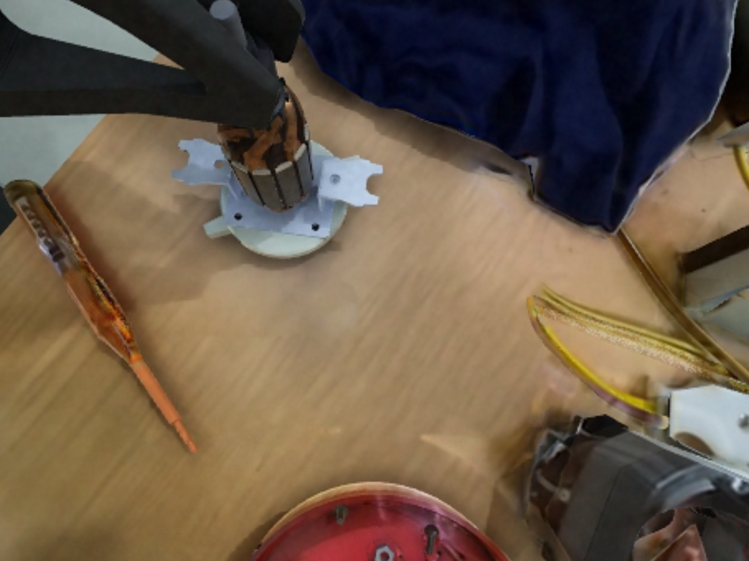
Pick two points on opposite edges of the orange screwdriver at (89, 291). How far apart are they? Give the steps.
True span ~ 13.8 cm
Edges: (15, 180), (197, 452)
Span in the image = sqrt((197 - 15)**2 + (452 - 180)**2) = 327 px
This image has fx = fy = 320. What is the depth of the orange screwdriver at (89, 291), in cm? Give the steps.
Depth = focal length * true span / span in the image = 320 * 13.8 / 327 = 13.5 cm
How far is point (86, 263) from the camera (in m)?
0.137
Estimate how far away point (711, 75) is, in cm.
12.6
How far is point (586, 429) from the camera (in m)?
0.120
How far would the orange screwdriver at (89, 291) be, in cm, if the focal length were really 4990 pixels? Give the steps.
Depth = focal length * true span / span in the image = 4990 * 13.8 / 327 = 210.6 cm
